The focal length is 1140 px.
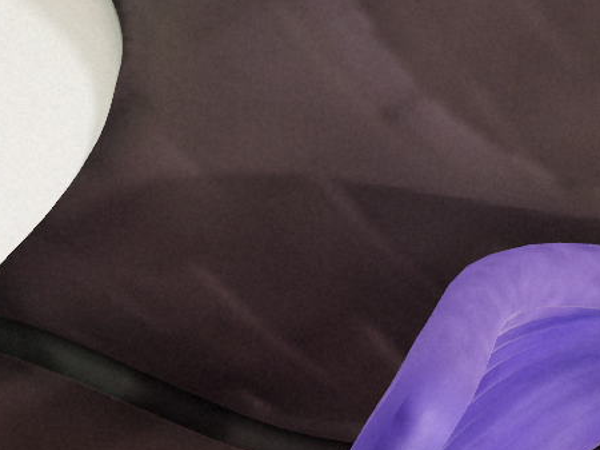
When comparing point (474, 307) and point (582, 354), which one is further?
point (582, 354)

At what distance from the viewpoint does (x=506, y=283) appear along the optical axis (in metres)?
0.112

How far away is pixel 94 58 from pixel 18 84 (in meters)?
0.012

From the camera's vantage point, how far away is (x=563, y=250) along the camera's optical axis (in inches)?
4.74

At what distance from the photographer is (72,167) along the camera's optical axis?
3.83 inches

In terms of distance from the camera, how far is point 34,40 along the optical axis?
97 mm

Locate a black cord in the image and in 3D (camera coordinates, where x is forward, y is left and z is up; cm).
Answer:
(88, 367), at (14.2, 2.6, -1.8)

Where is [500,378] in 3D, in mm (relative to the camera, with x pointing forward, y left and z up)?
(131, -23, -18)

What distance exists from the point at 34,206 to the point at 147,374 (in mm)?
58

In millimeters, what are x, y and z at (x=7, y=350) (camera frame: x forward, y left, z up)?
(139, 35, -15)

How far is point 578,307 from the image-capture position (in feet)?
0.409

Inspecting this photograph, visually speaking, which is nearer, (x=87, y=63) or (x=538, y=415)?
(x=87, y=63)

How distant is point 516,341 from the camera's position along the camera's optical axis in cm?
12.8

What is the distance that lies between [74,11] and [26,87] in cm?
1.3

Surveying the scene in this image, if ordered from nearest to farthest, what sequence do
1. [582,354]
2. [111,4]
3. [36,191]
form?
[36,191], [111,4], [582,354]

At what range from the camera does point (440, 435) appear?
100mm

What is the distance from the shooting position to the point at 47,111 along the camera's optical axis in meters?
0.095
